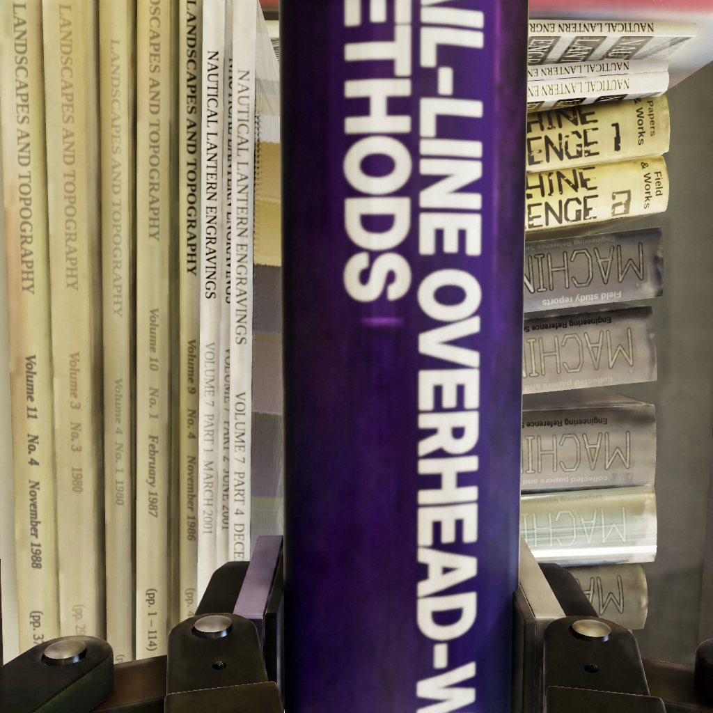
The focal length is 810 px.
Measured in 3D, the distance from the point at (x=290, y=427) to the white journal at (x=211, y=260) is 4.9 inches.
Relative to the camera, the white journal at (x=211, y=260) sits at a depth of 9.3 inches.
The grey volume at (x=556, y=264) lies at a distance from the point at (x=515, y=364) of about 11.9 inches.
The real-world distance between the point at (x=708, y=409) and the point at (x=308, y=90) is approximately 21.4 inches.
Of the point at (x=252, y=108) and the grey volume at (x=556, y=264), nearest the camera position is the point at (x=252, y=108).
Measured from the camera, the point at (x=597, y=668) is 3.9 inches away.
Measured from the camera, the point at (x=290, y=427) is 4.8 inches away.
The camera is separated from the point at (x=515, y=364) by 4.8 inches.
